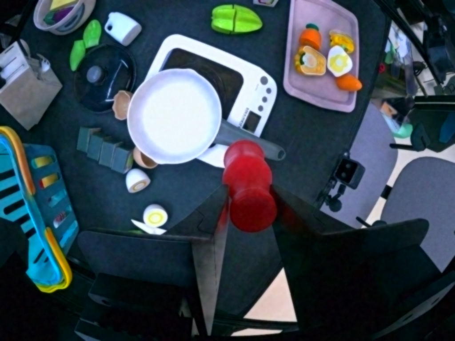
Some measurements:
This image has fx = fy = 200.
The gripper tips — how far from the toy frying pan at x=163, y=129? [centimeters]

18.8 centimeters.

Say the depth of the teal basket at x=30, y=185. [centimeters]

17.3 centimeters.

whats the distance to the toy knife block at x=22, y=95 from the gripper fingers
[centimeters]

33.5 centimeters.

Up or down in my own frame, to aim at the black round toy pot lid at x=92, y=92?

Up.

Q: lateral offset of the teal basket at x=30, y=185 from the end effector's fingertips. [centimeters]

26.2 centimeters to the left.

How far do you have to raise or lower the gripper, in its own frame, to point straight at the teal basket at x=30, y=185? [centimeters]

3.2 centimeters down.

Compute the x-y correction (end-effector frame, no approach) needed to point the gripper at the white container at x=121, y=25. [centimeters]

16.9 centimeters to the left, 16.3 centimeters up.

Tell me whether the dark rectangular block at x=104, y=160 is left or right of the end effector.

Left.

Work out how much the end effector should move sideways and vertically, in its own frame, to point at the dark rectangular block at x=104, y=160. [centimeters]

18.9 centimeters to the left, 3.5 centimeters down.

